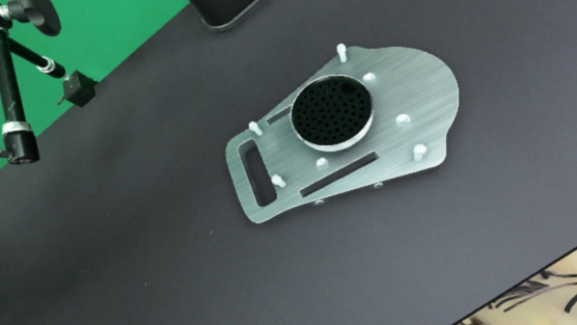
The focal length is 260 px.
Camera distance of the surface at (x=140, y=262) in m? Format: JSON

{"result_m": 0.372}

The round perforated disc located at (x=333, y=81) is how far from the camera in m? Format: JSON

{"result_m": 0.300}

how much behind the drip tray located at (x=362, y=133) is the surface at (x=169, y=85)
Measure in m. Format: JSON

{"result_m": 0.218}

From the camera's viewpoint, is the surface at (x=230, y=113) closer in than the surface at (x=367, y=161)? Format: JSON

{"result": false}

